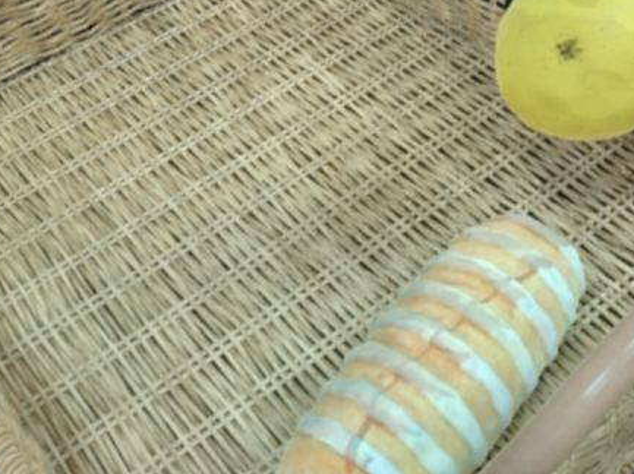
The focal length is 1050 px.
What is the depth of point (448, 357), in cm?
33.7
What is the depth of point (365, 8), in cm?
56.3
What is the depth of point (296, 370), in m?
0.393
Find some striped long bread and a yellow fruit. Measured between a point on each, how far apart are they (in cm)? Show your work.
Striped long bread: at (478, 326), depth ≈ 34.4 cm
Yellow fruit: at (609, 31), depth ≈ 33.1 cm
Offset in the image plane ≈ 10.4 cm
Depth offset = 34.4 − 33.1 = 1.3 cm
Straight-line distance = √(offset in the image plane² + depth offset²) = √(10.4² + 1.3²) = 10.5 cm
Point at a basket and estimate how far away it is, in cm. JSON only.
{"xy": [264, 173], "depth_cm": 47.6}
